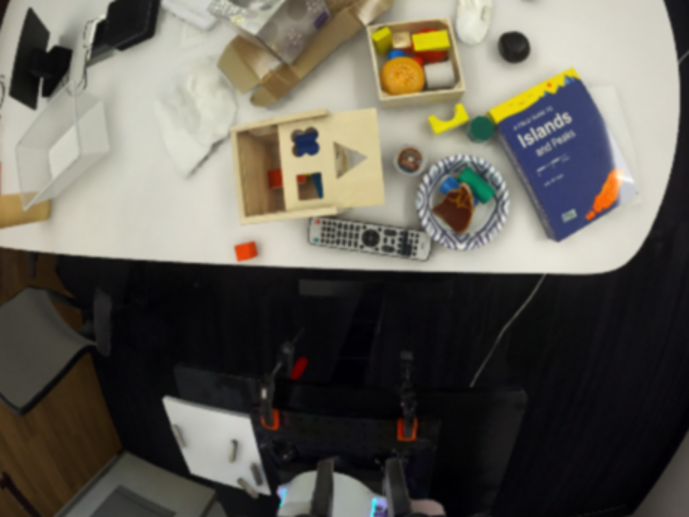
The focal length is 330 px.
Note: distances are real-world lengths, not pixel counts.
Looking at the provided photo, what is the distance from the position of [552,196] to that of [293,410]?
0.530m

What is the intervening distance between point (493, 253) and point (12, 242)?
150.9 cm

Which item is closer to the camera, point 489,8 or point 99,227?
point 489,8

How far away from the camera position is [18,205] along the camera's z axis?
57.4cm

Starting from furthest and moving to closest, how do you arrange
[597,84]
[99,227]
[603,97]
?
[99,227]
[597,84]
[603,97]

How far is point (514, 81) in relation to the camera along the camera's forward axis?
1.494 feet

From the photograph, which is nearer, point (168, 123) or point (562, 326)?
point (168, 123)

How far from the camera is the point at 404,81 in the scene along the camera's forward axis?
0.448 m

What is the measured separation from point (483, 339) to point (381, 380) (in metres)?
0.494

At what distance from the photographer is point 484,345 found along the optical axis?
1.322m

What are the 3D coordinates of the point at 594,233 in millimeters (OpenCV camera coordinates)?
(454, -46, 481)

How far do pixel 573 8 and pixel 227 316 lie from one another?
1.679m

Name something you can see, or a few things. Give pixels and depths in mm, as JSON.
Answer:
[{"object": "chair", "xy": [14, 332], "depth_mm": 798}, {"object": "yellow block", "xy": [441, 127], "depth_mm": 471}, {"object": "blue book", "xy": [541, 120], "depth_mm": 422}, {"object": "small open wooden box", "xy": [396, 27], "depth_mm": 429}, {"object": "clear plastic container", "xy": [63, 127], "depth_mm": 611}, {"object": "white slab", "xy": [209, 435], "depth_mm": 524}]

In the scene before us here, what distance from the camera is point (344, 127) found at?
40.1 centimetres

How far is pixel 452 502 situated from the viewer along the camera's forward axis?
0.481m

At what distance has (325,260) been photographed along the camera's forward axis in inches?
22.81

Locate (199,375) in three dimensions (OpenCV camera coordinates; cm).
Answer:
(-25.2, 20.2, 51.0)

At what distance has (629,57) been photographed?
0.387 metres
